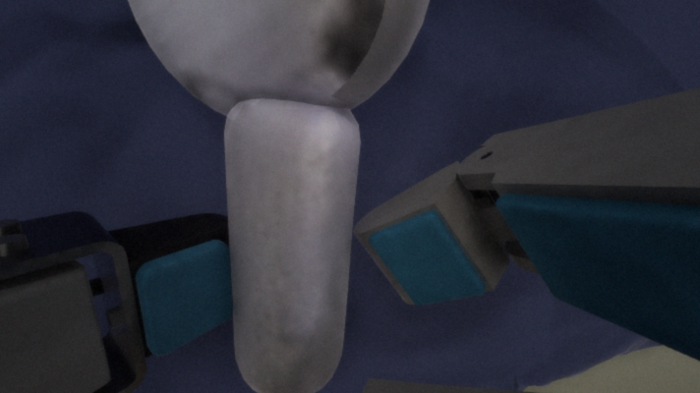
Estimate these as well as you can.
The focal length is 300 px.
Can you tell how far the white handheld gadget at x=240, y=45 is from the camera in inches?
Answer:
2.2 inches
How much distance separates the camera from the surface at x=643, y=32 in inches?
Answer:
3.5 inches
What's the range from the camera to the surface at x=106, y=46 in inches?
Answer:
3.2 inches
